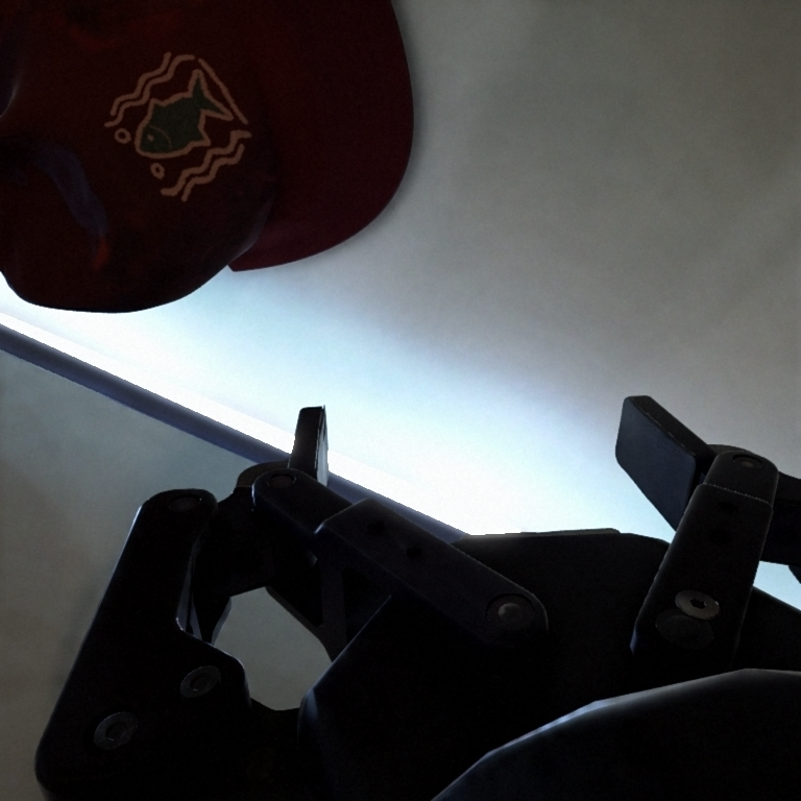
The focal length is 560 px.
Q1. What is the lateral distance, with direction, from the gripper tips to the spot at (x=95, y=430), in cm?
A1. 19.3 centimetres to the left

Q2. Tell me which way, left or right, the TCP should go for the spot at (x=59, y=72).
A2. left

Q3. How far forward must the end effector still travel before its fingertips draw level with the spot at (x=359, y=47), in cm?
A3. ~16.3 centimetres

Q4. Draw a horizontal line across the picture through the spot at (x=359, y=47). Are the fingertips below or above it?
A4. below

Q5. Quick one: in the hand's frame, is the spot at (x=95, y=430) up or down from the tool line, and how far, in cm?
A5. 7.5 centimetres down

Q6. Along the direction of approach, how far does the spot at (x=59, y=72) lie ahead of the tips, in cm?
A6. ~15.5 centimetres

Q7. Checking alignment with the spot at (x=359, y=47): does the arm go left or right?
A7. left

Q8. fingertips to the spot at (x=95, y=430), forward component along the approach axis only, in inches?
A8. ~5.9 inches

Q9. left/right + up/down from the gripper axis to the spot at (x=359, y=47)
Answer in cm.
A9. 3.1 centimetres to the left and 12.2 centimetres up

